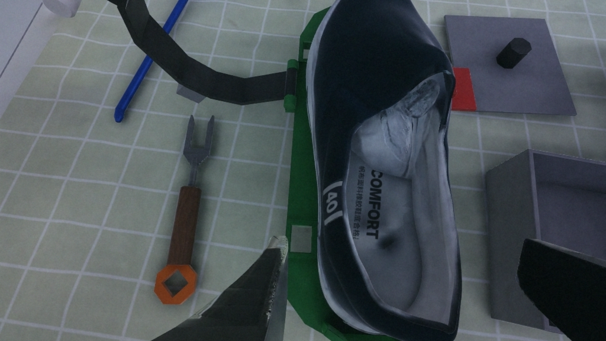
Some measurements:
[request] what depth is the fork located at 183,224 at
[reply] It's about 225 millimetres away.
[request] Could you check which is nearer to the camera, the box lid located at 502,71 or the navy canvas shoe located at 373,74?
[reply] The navy canvas shoe is the nearer one.
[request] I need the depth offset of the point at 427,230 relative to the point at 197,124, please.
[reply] That's about -112 millimetres.
